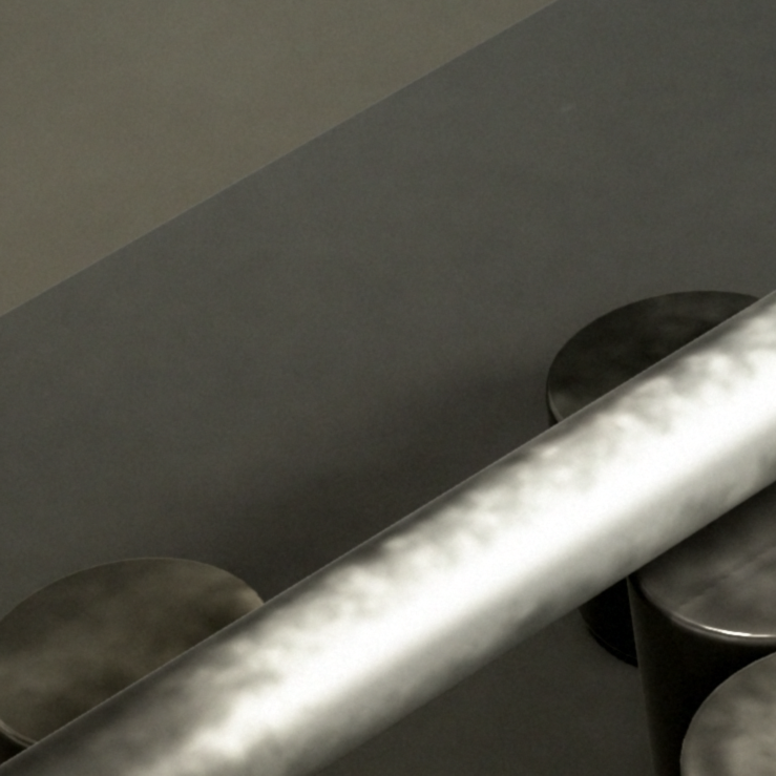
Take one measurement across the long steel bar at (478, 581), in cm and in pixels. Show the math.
Physical size ~ 2.2 cm
Edge pixels: (430, 501), (518, 645)
Size in pixels = sqrt((518 - 430)**2 + (645 - 501)**2) = 169 px
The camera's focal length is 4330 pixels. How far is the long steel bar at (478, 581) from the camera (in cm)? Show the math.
Depth = focal length * physical size / size in pixels = 4330 * 2.2 / 169 = 56.4 cm
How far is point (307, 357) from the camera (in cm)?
72.0
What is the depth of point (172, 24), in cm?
81.2
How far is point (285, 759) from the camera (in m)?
0.539
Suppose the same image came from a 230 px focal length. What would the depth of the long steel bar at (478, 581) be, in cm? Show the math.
Depth = focal length * physical size / size in pixels = 230 * 2.2 / 169 = 3.0 cm
